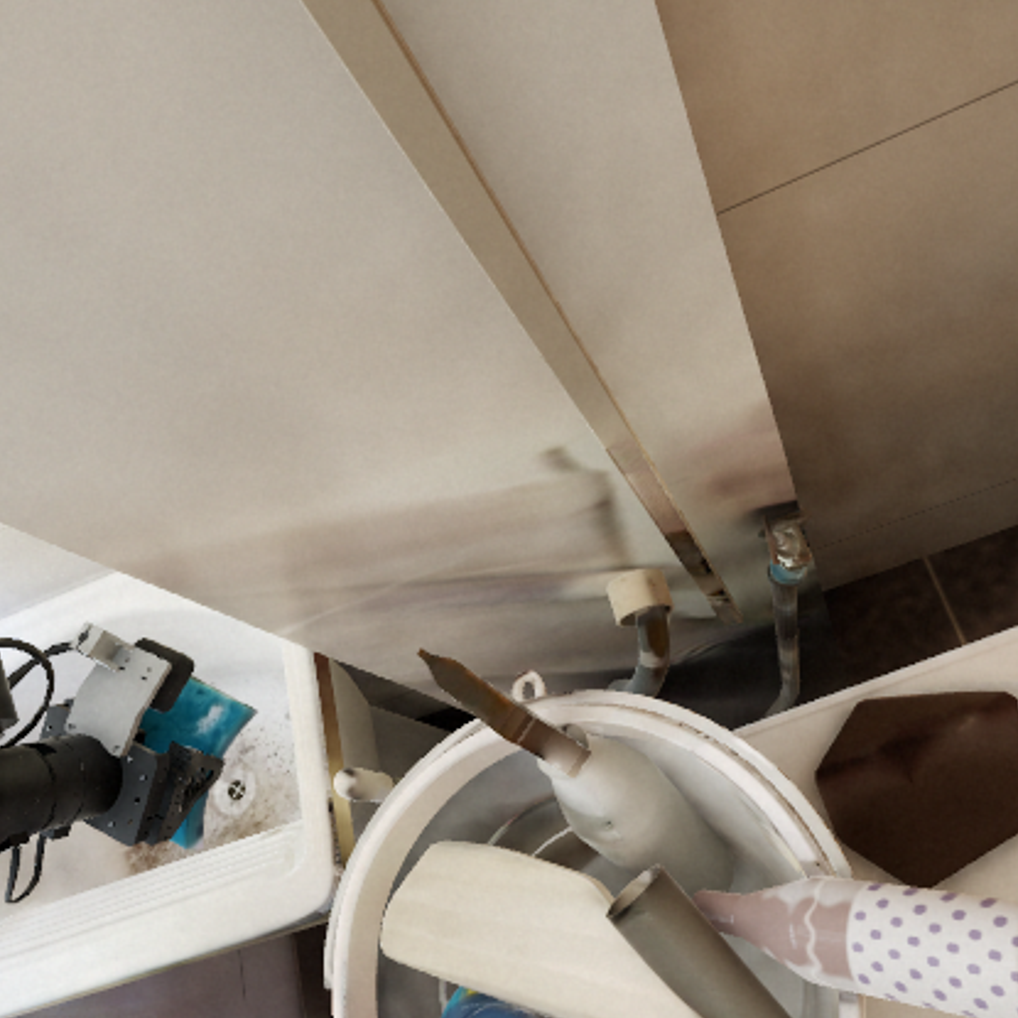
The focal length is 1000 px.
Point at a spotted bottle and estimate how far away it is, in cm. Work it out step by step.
Location: (840, 928)
Opposite edges: (867, 995), (891, 886)
Apparent size = sqrt((891 - 867)^2 + (995 - 886)^2) = 112 px
Actual size ≈ 5.2 cm
Distance from the camera = focal length * actual size / apparent size = 1000 * 5.2 / 112 = 46.4 cm
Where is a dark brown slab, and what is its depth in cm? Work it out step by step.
Location: (908, 796)
Opposite edges: (907, 694), (944, 879)
Apparent size = sqrt((944 - 907)^2 + (879 - 694)^2) = 189 px
Actual size ≈ 12.9 cm
Distance from the camera = focal length * actual size / apparent size = 1000 * 12.9 / 189 = 68.3 cm
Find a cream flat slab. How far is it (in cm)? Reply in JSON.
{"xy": [585, 962], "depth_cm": 54.6}
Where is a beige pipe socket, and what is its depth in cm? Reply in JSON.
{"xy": [634, 599], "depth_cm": 80.1}
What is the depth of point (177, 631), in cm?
105.2
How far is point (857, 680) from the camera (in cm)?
158.6
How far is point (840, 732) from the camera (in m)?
0.748
